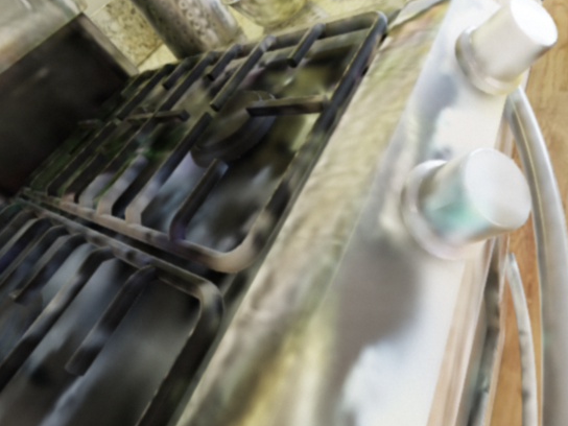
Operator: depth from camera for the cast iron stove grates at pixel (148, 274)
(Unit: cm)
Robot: 18.6 centimetres
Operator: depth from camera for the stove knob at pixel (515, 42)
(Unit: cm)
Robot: 15.6 centimetres
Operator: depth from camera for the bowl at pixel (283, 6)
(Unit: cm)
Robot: 38.2 centimetres
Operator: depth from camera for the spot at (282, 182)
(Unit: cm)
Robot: 17.5 centimetres
